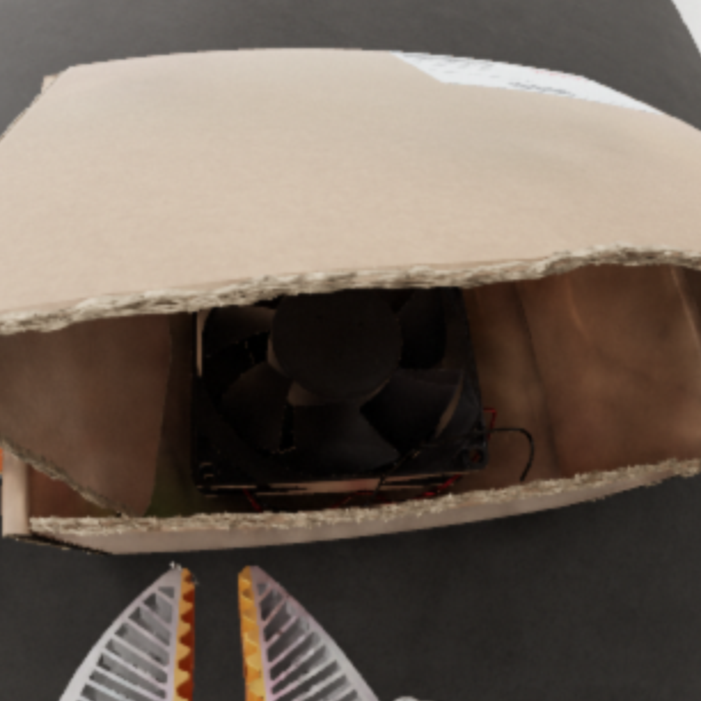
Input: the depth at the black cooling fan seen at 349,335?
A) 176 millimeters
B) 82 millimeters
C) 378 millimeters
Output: A)
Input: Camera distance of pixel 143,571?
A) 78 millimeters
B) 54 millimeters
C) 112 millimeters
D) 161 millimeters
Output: D)
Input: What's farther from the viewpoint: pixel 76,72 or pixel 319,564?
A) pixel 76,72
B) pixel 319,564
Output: B)
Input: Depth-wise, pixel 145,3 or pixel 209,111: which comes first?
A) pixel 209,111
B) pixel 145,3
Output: A)
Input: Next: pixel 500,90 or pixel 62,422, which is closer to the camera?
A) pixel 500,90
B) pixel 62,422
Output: B)
